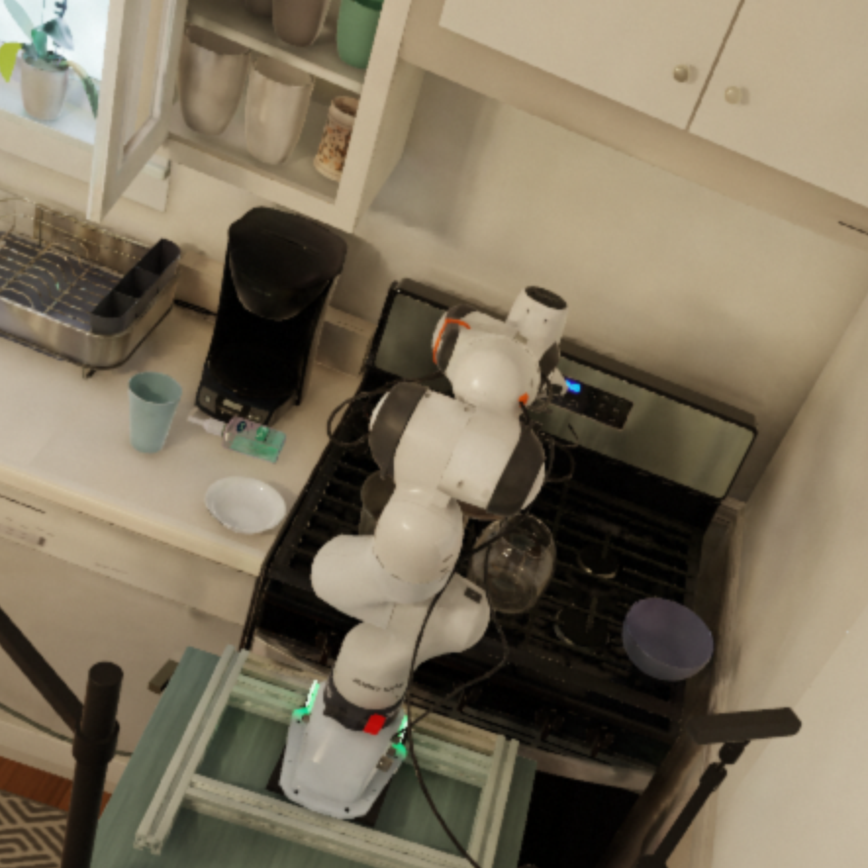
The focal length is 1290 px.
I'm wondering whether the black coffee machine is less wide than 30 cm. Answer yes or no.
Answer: yes
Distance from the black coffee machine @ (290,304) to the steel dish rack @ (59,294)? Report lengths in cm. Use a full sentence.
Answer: A straight line from the steel dish rack @ (59,294) to the black coffee machine @ (290,304) would be 52 cm long.
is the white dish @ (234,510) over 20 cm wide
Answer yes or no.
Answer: no
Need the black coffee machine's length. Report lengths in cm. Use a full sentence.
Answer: From one end to the other, the black coffee machine is roughly 39 cm.
